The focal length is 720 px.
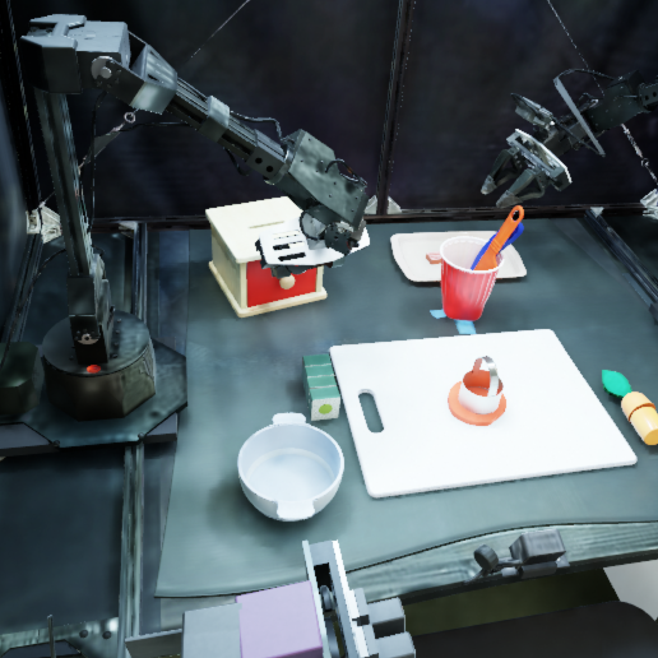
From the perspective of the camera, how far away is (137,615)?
28.26 inches

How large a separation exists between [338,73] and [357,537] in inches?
29.84

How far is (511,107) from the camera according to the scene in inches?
50.62

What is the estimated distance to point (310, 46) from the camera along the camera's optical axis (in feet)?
3.799

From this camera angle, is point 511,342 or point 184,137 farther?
point 184,137

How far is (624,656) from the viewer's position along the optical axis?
0.867m

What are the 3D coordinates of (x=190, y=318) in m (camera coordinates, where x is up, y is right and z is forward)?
(0.016, -0.208, 1.106)

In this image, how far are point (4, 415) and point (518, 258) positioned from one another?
2.804ft

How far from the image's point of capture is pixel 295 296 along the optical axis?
3.764 feet

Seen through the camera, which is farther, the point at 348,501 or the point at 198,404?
the point at 198,404

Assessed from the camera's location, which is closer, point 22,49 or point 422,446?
point 22,49

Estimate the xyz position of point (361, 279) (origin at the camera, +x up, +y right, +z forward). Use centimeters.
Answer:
(8.3, 5.6, 121.6)

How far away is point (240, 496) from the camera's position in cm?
85.6

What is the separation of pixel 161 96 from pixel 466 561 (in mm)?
584

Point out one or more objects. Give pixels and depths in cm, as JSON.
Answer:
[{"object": "steel biscuit cutter", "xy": [478, 406], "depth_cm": 95.1}, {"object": "toy carrot", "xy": [614, 385], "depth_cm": 101.0}, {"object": "white cutting board", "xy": [426, 446], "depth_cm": 92.2}, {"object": "light blue bowl", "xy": [293, 483], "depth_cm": 87.1}]

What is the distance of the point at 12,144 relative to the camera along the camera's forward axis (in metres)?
1.159

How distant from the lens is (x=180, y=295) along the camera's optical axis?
3.785ft

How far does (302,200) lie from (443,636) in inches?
21.76
